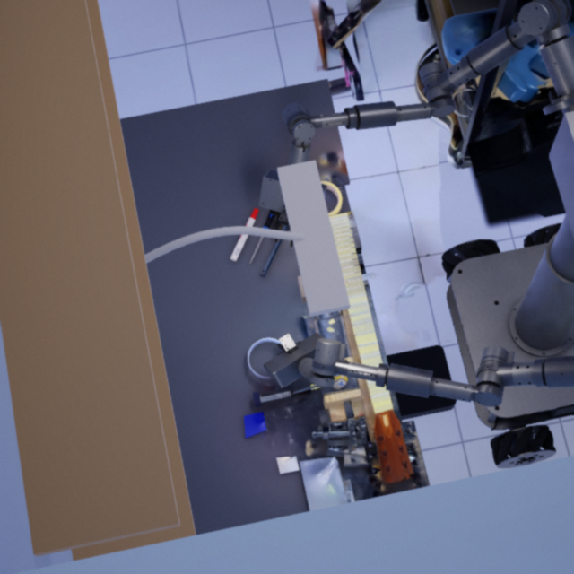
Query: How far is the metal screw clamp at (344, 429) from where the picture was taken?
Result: 3.16 m
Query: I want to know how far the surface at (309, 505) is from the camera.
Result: 3.11 m
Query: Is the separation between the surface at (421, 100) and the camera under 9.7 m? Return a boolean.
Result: true
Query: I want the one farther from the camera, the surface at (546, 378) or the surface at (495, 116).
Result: the surface at (495, 116)
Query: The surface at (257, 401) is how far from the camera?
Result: 3.18 m
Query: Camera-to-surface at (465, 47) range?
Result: 3.85 m
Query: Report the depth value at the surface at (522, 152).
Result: 3.82 m
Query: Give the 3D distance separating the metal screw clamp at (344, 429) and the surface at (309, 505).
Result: 0.20 m
